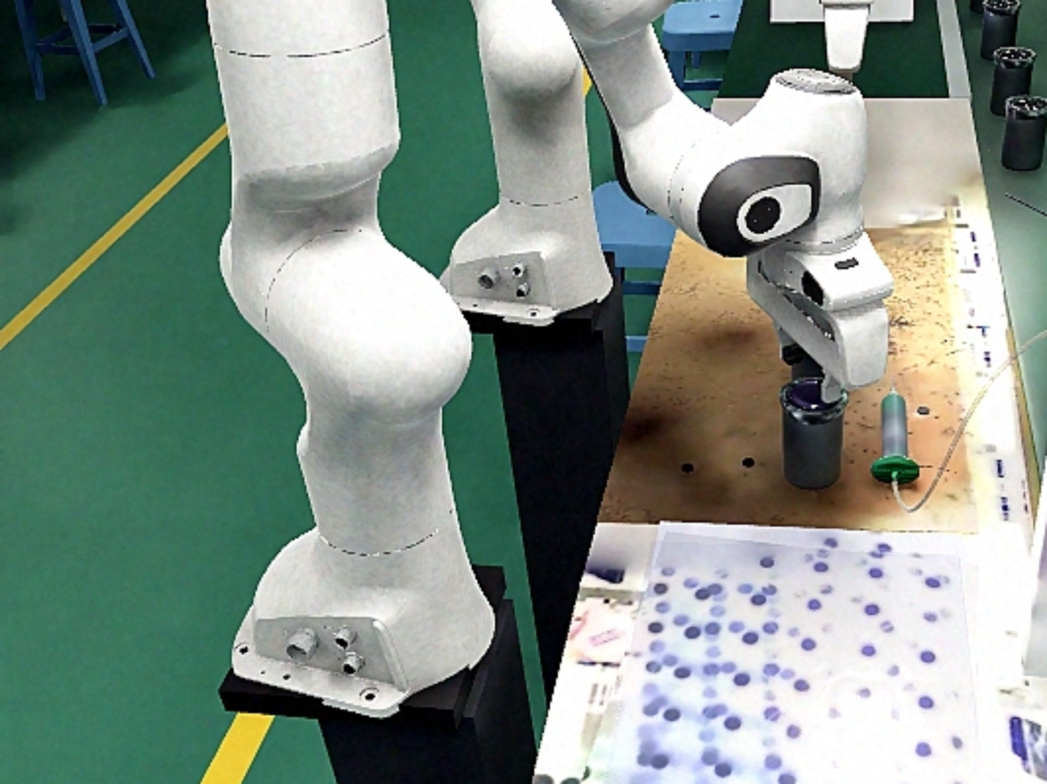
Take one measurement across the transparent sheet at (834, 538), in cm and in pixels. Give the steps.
Physical size ≈ 28.5 cm
Endpoints: (660, 525), (964, 549)
Size in pixels = √((964 − 660)² + (549 − 525)²) = 305 px
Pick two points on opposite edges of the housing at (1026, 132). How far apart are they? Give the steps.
Physical size ≈ 10.8 cm
Endpoints: (1023, 170), (1030, 96)
Size in pixels = √((1030 − 1023)² + (170 − 96)²) = 74 px
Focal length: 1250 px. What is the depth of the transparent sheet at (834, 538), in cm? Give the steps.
Depth = focal length × physical size ÷ size in pixels = 1250 × 28.5 ÷ 305 = 116.8 cm
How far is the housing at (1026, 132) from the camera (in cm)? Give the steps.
Depth = focal length × physical size ÷ size in pixels = 1250 × 10.8 ÷ 74 = 182.4 cm
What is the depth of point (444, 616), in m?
1.016
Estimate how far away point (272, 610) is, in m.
1.023
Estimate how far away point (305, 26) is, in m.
0.743
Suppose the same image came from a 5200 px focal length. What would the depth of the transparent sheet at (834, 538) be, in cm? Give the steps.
Depth = focal length × physical size ÷ size in pixels = 5200 × 28.5 ÷ 305 = 485.9 cm
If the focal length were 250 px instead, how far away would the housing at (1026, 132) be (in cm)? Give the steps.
Depth = focal length × physical size ÷ size in pixels = 250 × 10.8 ÷ 74 = 36.5 cm
